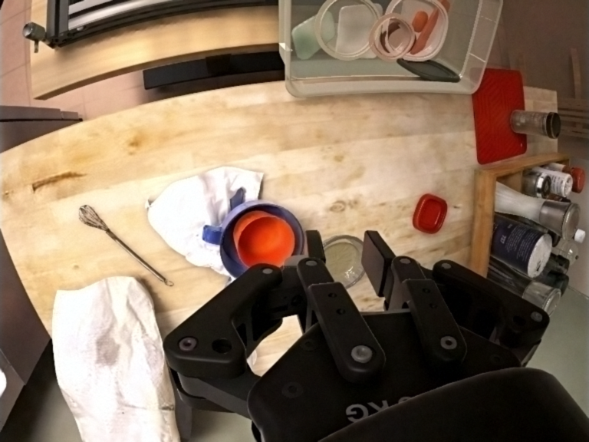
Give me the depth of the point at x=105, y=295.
about 33.2 centimetres

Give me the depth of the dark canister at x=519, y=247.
about 41.9 centimetres

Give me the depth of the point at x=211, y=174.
about 36.6 centimetres

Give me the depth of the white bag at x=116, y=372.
about 31.7 centimetres

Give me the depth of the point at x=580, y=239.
about 44.9 centimetres

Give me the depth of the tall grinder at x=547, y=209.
about 36.0 centimetres

